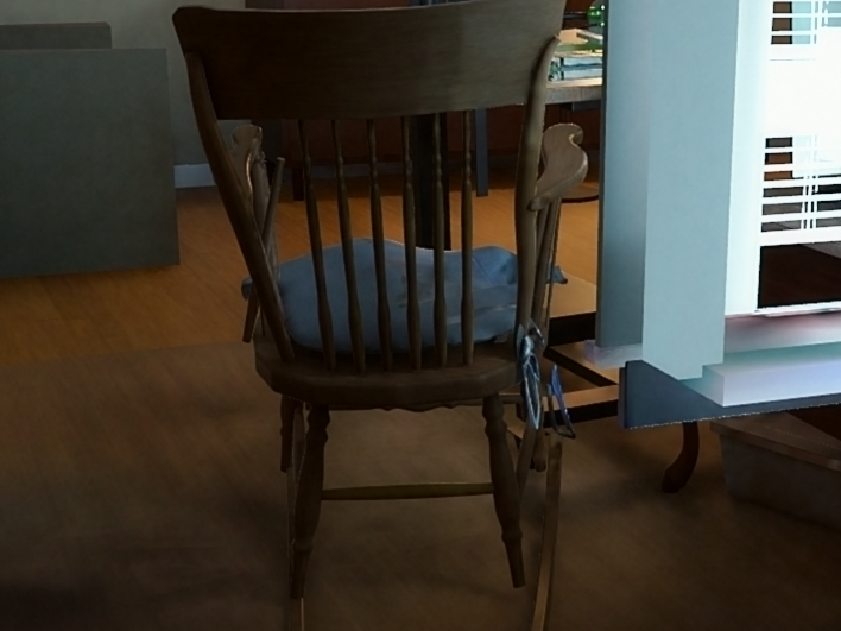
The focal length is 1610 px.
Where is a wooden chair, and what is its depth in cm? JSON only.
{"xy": [264, 51], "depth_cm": 201.5}
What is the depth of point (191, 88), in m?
2.03
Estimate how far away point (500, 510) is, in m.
2.37
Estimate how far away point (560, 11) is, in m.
2.05
